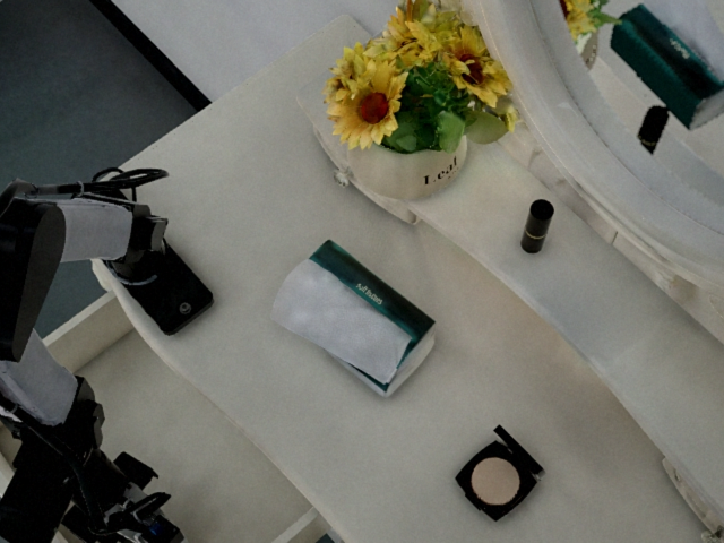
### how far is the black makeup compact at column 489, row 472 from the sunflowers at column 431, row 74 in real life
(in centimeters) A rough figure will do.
approx. 41 cm

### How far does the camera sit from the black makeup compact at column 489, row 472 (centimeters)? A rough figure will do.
approx. 109 cm

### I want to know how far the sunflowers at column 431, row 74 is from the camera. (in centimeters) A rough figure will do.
approx. 101 cm

